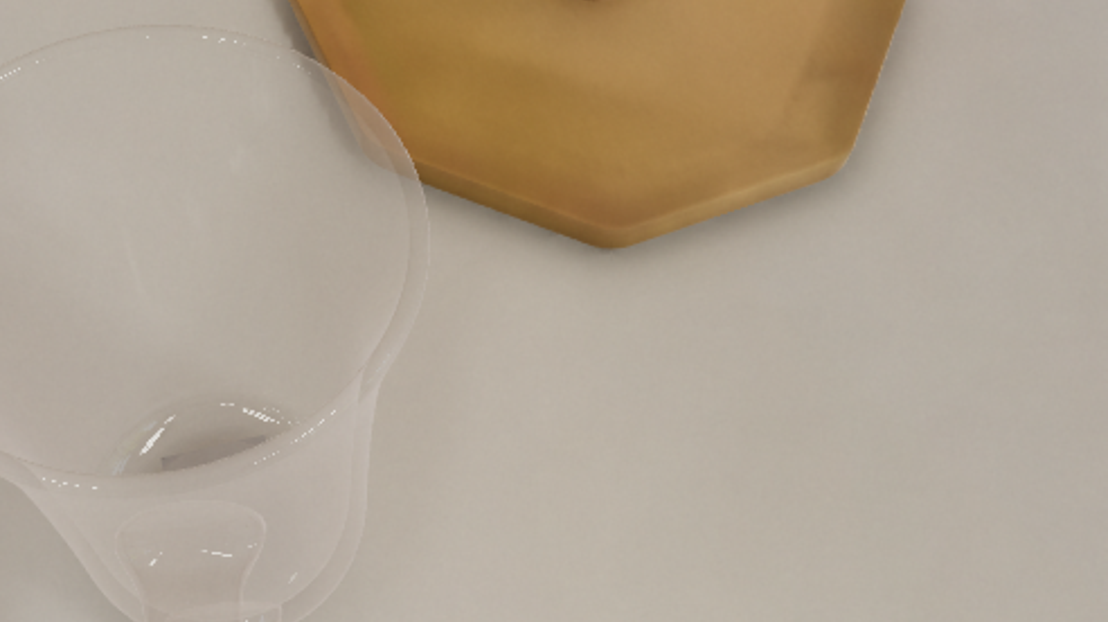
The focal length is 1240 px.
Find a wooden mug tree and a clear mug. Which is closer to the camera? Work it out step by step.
Wooden mug tree: at (627, 43), depth ~ 32.0 cm
Clear mug: at (212, 325), depth ~ 25.1 cm
Comparison: 25.1 < 32.0
Closer: clear mug
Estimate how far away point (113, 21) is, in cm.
33.6
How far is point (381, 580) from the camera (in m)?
0.265
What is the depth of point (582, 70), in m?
0.316
